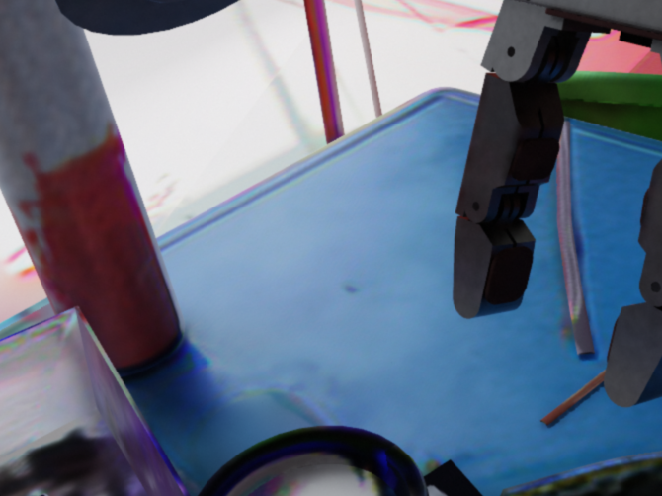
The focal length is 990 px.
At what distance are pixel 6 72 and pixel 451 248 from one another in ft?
1.15

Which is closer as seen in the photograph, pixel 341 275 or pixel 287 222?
pixel 341 275

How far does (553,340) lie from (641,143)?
0.28 m

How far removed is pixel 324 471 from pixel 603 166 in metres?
0.57

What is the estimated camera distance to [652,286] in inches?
16.81

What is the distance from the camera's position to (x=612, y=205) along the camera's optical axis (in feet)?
2.56

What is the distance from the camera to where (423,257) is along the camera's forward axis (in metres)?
0.77

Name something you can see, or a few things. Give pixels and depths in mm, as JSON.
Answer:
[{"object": "thin strip", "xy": [570, 257], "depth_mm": 727}]

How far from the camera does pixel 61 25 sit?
0.60 m

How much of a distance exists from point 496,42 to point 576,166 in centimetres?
38.0

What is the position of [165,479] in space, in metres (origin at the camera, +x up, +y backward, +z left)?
(-0.121, -0.523, 0.086)

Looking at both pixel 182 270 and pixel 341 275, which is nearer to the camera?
pixel 341 275

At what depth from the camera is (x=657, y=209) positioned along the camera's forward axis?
0.42 meters

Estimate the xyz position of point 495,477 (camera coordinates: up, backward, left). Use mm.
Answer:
(-132, -564, -94)

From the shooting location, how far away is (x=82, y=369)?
675mm

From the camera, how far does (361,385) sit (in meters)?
0.66

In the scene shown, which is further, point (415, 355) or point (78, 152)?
point (415, 355)

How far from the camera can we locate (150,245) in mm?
697
